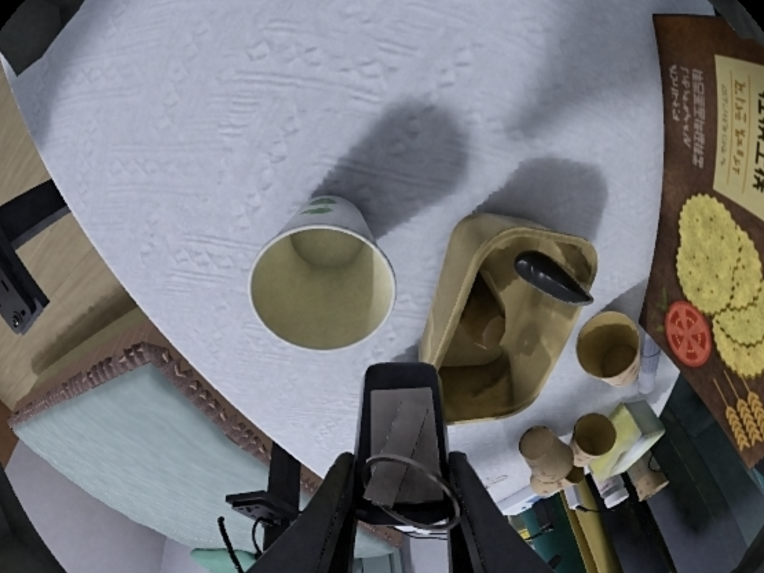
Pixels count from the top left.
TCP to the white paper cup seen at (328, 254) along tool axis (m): 0.15
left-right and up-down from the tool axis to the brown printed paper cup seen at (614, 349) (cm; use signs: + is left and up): (-26, -10)
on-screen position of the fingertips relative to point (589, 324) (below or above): below
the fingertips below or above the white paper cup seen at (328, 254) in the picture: below
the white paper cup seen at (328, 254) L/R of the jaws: left
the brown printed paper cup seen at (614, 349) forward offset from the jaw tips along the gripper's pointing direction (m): 0.21
